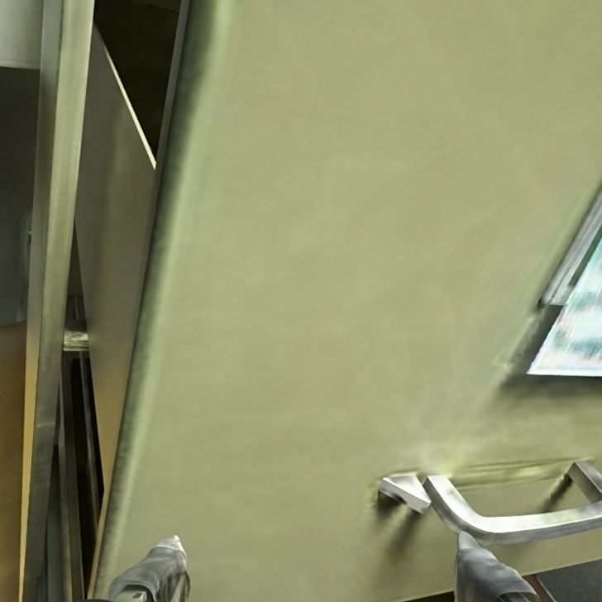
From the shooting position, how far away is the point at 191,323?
0.512ft

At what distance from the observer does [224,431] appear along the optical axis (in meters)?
0.18

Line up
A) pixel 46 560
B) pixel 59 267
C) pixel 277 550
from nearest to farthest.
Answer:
pixel 277 550 < pixel 59 267 < pixel 46 560

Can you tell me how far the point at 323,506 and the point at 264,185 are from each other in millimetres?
137

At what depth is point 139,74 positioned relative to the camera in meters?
0.73

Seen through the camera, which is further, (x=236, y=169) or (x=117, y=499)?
(x=117, y=499)

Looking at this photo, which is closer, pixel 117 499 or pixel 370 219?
pixel 370 219

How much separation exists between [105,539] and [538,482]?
0.20 m

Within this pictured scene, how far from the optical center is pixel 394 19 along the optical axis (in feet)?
0.43

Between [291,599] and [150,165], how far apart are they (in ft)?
0.64

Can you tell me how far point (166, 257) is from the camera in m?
0.14

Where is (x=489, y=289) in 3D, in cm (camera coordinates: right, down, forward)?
(6.2, -0.4, 19.0)

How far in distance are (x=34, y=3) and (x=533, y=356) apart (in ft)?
3.18

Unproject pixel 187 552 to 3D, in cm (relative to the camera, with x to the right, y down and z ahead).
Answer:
(-4.1, 9.1, 21.1)

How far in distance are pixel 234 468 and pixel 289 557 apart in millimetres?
67

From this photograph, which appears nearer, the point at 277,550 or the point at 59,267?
the point at 277,550

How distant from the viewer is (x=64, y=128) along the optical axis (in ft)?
1.09

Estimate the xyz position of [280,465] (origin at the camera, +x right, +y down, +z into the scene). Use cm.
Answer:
(-0.7, 5.7, 20.2)

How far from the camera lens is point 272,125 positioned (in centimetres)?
13.4

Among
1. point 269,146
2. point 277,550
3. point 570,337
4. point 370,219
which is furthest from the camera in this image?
point 277,550

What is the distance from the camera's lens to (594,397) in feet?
0.82

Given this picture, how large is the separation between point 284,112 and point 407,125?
33 mm

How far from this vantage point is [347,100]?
13.7 cm
